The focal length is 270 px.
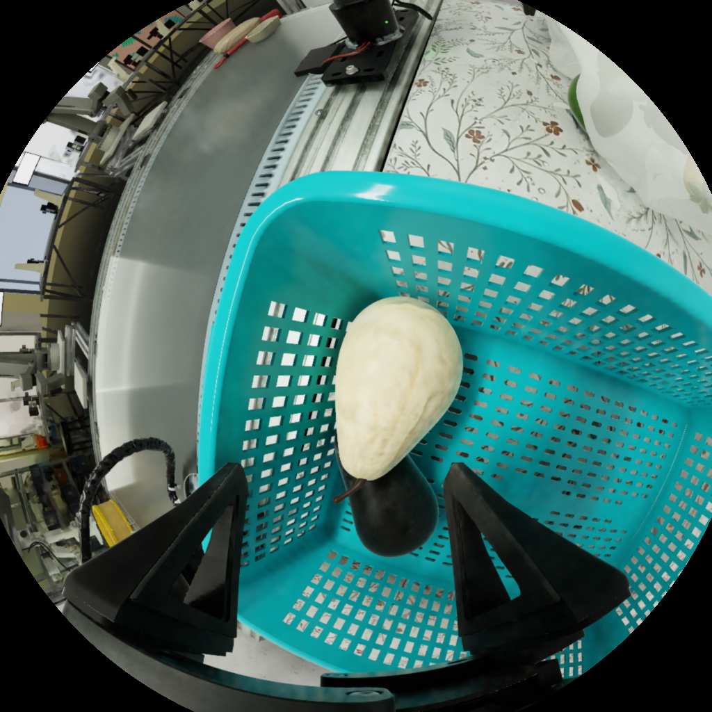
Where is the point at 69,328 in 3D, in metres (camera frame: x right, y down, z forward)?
(-0.816, -0.078, 0.452)

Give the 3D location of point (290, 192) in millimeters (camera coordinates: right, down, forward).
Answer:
(-23, -58, 81)

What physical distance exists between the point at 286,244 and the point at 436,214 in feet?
0.190

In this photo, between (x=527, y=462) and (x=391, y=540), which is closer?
(x=391, y=540)

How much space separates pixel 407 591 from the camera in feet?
0.495

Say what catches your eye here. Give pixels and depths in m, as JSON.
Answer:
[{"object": "turquoise plastic basket", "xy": [301, 263], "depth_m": 0.107}, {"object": "cream white fruit", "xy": [396, 393], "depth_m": 0.106}]

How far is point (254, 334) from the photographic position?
101mm

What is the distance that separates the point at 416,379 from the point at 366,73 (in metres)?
0.275

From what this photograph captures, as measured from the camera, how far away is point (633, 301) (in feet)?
0.177

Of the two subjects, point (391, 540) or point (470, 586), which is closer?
point (470, 586)

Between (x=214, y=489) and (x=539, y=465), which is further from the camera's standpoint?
(x=539, y=465)

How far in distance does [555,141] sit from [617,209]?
74mm

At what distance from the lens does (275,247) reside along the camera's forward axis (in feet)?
0.310

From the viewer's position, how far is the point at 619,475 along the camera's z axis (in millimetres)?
118

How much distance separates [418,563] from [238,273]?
0.237 meters

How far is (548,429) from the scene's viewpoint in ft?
0.463

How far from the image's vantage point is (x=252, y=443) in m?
0.230

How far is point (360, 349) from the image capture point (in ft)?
0.379
